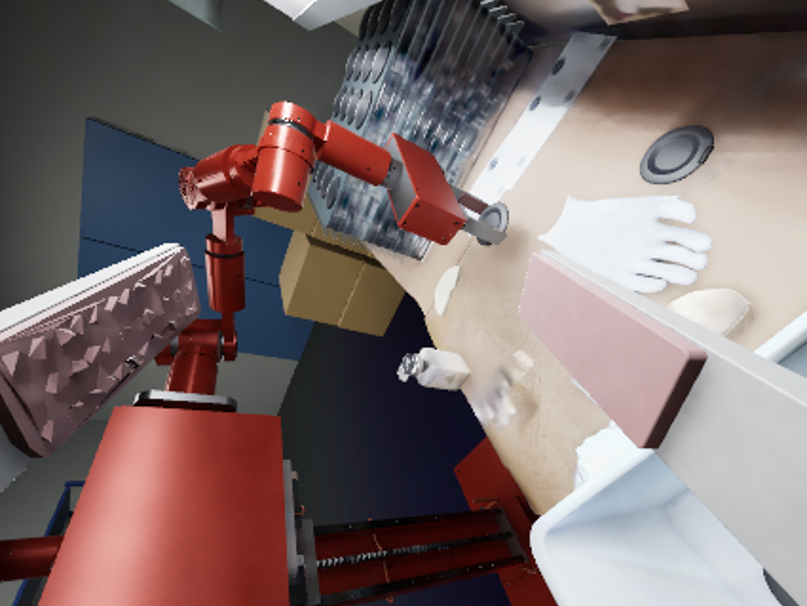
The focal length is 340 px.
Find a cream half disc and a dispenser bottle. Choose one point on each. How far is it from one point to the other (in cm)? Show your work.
Cream half disc: pixel (443, 295), depth: about 68.6 cm
Dispenser bottle: pixel (426, 365), depth: about 55.7 cm
Difference in the image plane: about 13.7 cm
Depth difference = 68.6 - 55.7 = 12.9 cm
Straight-line distance = sqrt(difference in the image plane^2 + depth difference^2) = sqrt(13.7^2 + 12.9^2) = 18.8 cm
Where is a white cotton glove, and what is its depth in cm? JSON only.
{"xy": [618, 253], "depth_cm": 40.9}
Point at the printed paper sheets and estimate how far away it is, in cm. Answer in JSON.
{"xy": [564, 80], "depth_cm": 53.7}
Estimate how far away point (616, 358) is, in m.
0.062
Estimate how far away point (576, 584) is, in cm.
28.9
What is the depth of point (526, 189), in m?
0.558
